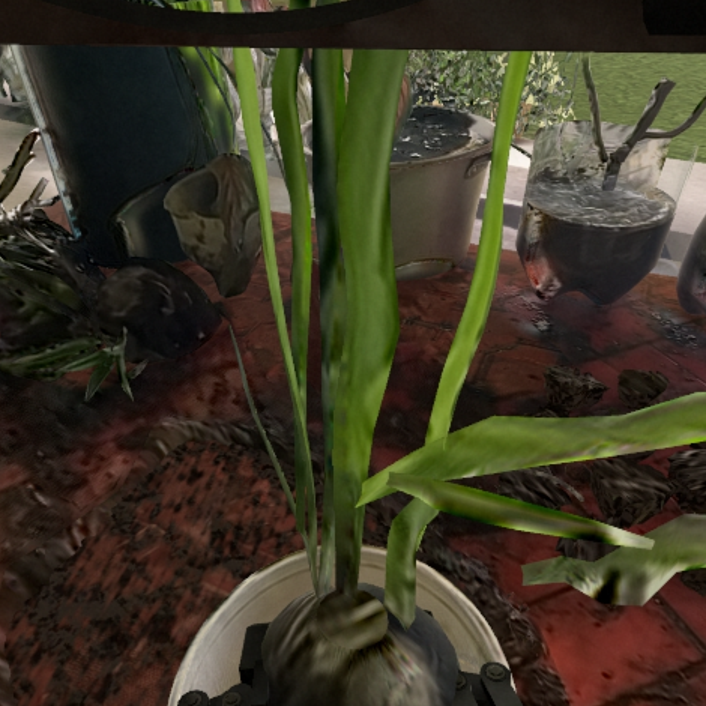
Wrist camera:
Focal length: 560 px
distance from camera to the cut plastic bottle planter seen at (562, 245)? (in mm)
420 mm.
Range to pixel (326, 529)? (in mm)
133 mm.
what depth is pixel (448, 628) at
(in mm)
191 mm.
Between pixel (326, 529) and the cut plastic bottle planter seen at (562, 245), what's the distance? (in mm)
349 mm.
